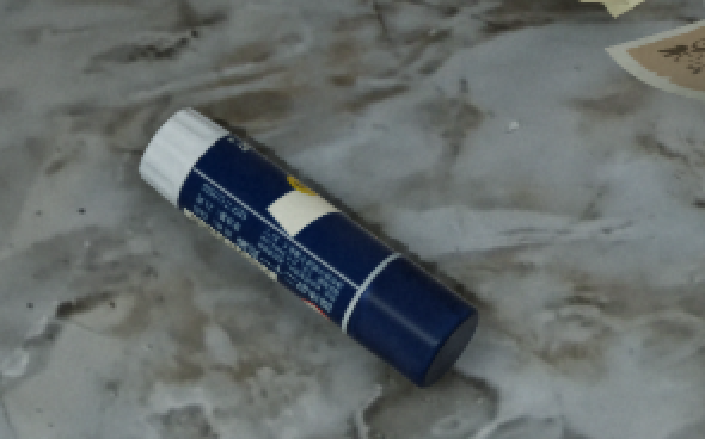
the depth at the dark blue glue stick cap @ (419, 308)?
107.0 cm
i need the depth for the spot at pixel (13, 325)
109.4 cm
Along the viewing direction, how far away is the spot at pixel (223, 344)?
109.3 cm
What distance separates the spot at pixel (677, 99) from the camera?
113.1 cm
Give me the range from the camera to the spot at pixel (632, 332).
109.8 cm
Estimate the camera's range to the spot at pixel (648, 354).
109.5 cm
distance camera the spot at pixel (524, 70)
113.3 cm
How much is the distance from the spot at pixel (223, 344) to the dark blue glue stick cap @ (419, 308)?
5.7 cm
